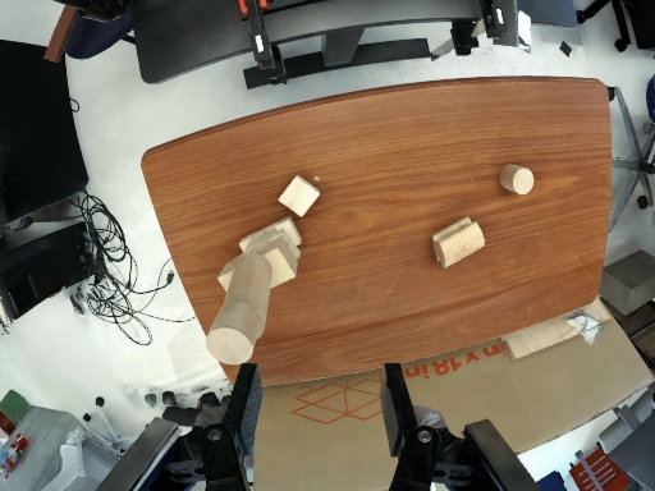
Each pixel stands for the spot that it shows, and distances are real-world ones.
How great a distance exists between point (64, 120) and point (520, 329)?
150.8 cm

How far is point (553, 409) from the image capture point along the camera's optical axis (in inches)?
11.89

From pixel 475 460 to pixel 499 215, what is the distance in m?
0.314

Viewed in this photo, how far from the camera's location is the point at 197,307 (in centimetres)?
36.8

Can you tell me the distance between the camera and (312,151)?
0.304 metres

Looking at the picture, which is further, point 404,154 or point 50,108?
point 50,108

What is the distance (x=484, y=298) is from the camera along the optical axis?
0.371 metres

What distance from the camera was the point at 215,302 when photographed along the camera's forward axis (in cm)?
36.5

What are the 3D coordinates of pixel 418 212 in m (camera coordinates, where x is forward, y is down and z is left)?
(0.329, -0.035, -0.098)

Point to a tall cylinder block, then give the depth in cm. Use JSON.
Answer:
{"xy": [248, 276], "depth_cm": 22.1}

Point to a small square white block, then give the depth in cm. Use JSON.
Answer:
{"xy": [301, 191], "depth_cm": 30.3}

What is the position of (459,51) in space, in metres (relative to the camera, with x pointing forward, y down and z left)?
(0.357, -0.269, -0.184)

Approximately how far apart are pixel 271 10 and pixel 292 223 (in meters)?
0.241

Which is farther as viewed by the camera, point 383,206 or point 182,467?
point 383,206

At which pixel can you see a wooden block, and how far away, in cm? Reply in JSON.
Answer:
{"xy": [468, 237], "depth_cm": 30.8}

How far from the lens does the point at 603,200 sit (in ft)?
1.061

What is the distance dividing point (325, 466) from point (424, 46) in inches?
43.75

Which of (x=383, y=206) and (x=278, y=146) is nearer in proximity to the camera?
(x=278, y=146)

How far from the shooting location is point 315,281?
357mm

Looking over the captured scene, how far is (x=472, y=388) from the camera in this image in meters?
0.368

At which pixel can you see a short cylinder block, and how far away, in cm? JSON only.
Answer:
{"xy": [520, 180], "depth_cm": 28.6}
